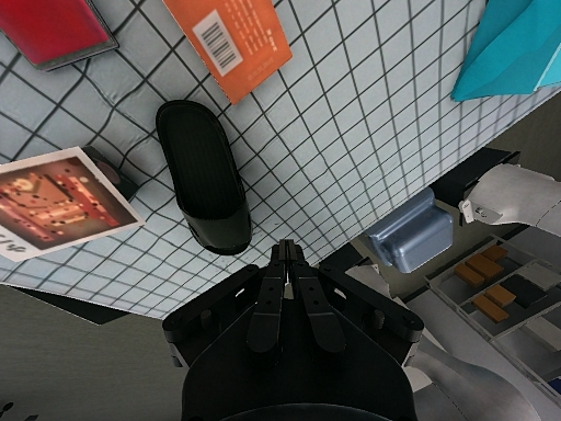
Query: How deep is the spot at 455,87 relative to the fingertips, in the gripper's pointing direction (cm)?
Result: 21.8 centimetres.
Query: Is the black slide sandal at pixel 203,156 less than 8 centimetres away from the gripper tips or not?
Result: no
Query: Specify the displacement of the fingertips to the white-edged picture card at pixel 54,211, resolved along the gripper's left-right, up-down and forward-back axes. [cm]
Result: About 23.0 centimetres to the left, 3.6 centimetres up and 1.6 centimetres forward.
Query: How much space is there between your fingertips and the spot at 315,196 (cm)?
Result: The gap is 21.8 centimetres.
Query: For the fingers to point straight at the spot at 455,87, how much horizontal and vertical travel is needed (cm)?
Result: Move 31.4 centimetres to the right and 21.0 centimetres up.
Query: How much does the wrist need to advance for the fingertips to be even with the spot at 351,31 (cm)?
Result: 14.5 centimetres along the approach axis.
